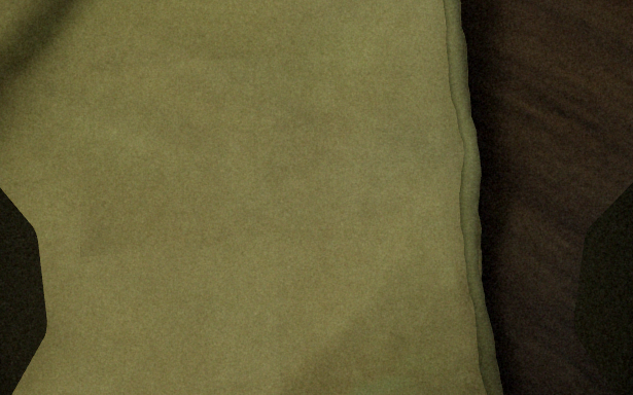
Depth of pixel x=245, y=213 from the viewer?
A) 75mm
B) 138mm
B
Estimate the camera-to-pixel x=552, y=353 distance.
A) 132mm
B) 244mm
A
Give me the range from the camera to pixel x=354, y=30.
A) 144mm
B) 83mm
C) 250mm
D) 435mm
A
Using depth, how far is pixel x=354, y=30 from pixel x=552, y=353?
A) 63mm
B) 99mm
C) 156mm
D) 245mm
A
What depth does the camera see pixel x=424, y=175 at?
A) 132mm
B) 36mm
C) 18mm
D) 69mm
A
